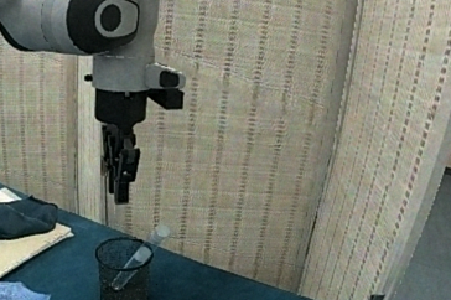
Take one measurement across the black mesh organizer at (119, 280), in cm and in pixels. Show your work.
True size ≈ 7.8 cm
Edges: (99, 276), (149, 276)
Apparent size = 149 - 99 = 50 px
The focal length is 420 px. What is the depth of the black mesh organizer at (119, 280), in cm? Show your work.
Depth = focal length · true size / apparent size = 420 · 7.8 / 50 = 65.5 cm
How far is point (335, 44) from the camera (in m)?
0.837
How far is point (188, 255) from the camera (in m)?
1.015
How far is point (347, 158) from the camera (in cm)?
81.7
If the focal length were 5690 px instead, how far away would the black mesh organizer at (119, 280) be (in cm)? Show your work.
Depth = focal length · true size / apparent size = 5690 · 7.8 / 50 = 887.6 cm
